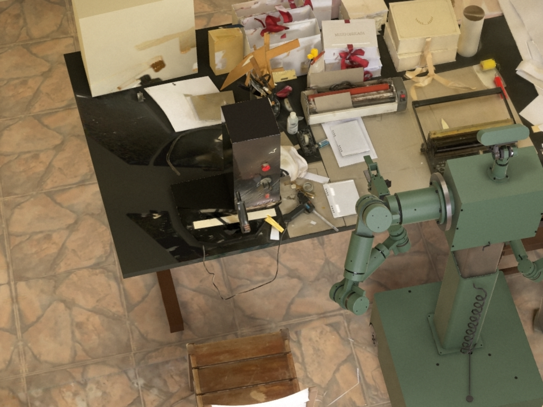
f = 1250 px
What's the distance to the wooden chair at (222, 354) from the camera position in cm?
The camera is 470 cm from the wooden chair at (222, 354).

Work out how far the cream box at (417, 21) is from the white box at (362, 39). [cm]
About 25 cm.

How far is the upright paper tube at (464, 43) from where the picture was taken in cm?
The upright paper tube at (464, 43) sits about 500 cm away.

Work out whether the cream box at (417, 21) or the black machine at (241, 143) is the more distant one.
I'd go with the cream box.

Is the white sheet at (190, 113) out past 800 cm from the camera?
No.

